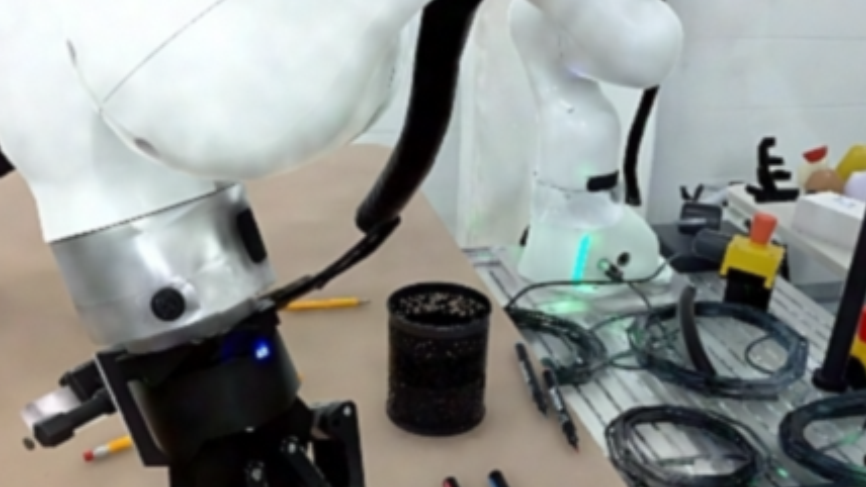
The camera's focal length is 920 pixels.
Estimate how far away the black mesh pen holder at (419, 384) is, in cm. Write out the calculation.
Physical size: about 12.8 cm
Opposite edges: (439, 280), (439, 436)
Apparent size = 436 - 280 = 156 px
Depth = focal length * physical size / apparent size = 920 * 12.8 / 156 = 75.5 cm
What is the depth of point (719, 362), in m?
1.169
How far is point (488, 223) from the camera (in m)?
2.502
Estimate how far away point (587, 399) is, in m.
1.071
